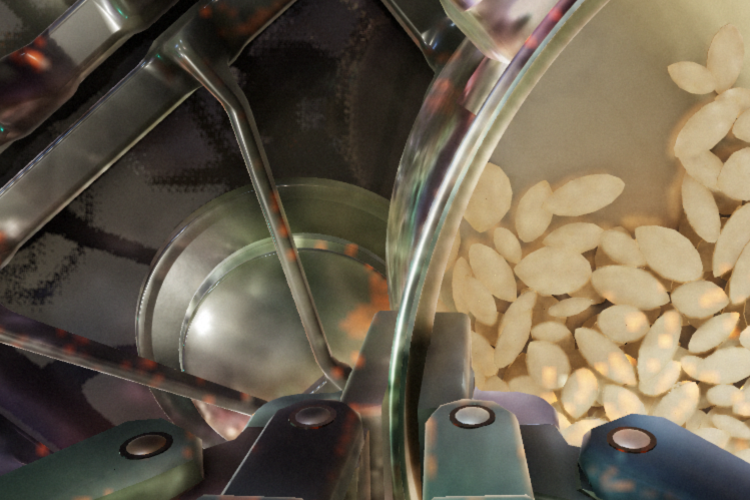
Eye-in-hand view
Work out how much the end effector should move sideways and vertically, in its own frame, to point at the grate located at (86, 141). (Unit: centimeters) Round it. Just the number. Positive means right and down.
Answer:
(-11, -2)
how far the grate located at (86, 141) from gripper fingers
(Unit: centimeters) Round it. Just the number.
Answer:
16
